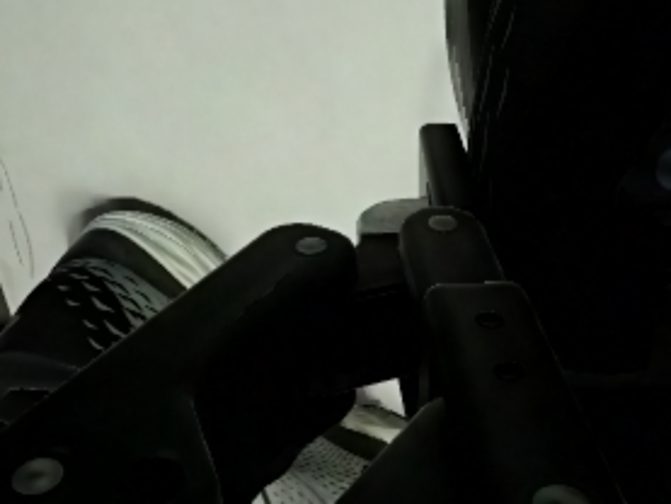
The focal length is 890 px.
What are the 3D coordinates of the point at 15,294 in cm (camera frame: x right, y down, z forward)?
(-17.7, 2.3, 51.4)

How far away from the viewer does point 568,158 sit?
0.12m

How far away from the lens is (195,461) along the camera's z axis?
0.09 metres

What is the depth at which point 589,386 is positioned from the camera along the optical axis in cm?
9.7

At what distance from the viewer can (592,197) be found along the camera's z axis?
4.69 inches

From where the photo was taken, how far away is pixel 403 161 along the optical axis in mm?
346

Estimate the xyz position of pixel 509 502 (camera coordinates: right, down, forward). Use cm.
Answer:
(1.5, 2.1, 7.3)

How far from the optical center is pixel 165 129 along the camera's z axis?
1.304ft

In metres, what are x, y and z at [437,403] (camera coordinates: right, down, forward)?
(0.011, 0.016, 0.096)

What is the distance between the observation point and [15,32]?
412mm

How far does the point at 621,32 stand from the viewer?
0.10m

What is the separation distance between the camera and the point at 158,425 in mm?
89
